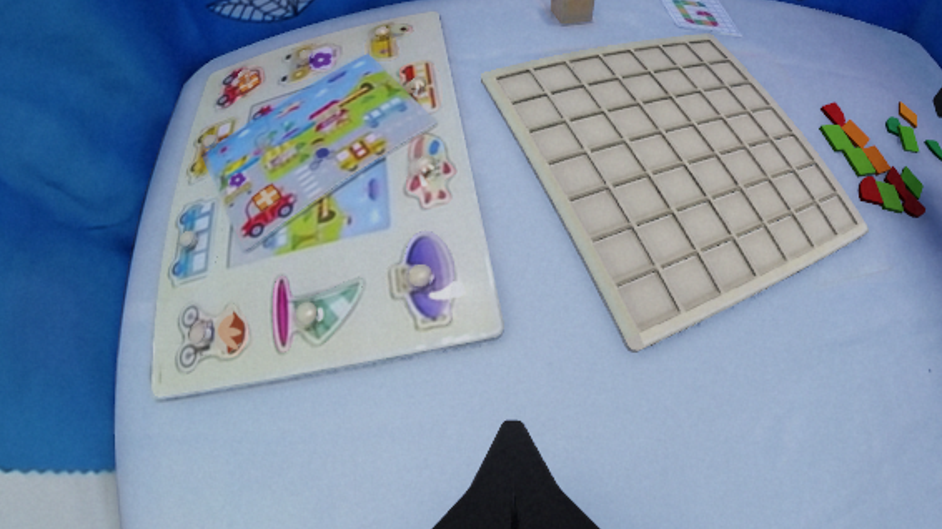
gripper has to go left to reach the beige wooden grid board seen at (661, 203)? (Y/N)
N.
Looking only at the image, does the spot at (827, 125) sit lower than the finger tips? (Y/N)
N.
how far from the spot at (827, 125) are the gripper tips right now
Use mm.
367 millimetres.
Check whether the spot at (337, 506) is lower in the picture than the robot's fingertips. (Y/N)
Y.
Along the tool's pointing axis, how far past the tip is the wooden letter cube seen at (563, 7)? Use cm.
29.9 centimetres.
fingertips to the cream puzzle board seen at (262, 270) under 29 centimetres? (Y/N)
Y.
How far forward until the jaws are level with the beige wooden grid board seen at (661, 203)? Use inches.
6.7 inches.
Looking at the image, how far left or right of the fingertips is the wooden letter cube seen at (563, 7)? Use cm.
Right by 4.4 centimetres.
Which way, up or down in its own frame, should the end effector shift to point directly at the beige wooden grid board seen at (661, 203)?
Up.
